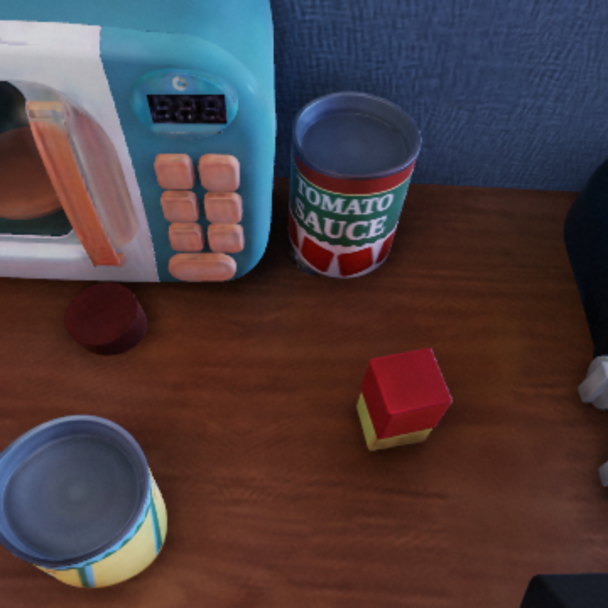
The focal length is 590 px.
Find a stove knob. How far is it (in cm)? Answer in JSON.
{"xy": [607, 372], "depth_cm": 30.4}
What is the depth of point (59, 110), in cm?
25.4
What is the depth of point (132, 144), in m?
0.265
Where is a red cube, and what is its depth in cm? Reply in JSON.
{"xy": [418, 404], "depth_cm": 26.2}
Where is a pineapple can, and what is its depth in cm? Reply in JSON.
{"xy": [71, 529], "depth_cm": 24.1}
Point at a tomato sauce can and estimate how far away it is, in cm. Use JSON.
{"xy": [343, 142], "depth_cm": 32.3}
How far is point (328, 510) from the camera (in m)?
0.297
